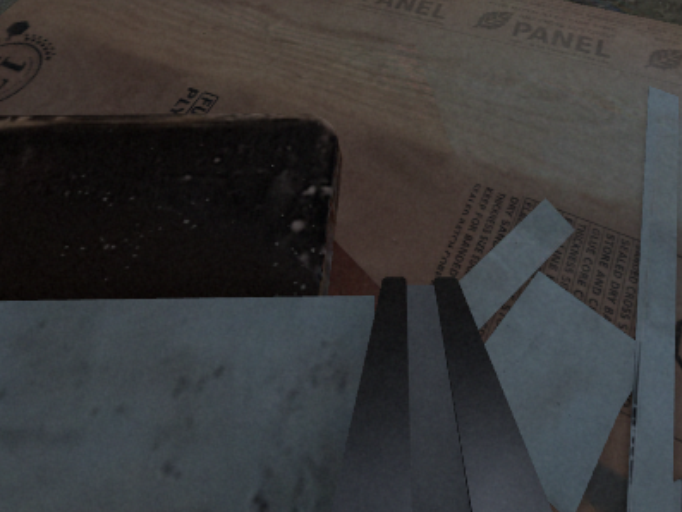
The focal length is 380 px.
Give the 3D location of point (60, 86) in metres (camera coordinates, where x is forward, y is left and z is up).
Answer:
(0.879, 0.586, 0.372)

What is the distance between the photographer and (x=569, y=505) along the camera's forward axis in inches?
18.80

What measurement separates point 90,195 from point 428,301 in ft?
0.461

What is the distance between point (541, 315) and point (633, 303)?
0.138 metres

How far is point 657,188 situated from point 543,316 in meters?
0.306

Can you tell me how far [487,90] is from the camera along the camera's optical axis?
680mm

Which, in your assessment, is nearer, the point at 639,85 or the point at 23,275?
the point at 23,275

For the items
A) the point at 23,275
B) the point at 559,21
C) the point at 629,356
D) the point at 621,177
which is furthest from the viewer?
the point at 559,21

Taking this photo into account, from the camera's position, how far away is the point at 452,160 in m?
0.649

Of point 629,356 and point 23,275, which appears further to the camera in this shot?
point 629,356

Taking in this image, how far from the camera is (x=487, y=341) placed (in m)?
0.550

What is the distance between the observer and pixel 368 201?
0.658 metres

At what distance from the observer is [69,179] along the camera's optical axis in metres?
0.158

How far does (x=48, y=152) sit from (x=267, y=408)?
0.137 meters

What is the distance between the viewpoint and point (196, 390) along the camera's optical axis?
107mm

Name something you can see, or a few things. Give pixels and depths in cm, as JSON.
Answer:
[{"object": "short white strip", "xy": [499, 265], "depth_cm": 57.6}, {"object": "long white strip", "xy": [658, 445], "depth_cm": 46.9}]

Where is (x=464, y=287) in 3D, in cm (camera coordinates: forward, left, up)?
(57.8, -19.4, -4.6)

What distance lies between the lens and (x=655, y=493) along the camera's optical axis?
45.8 cm
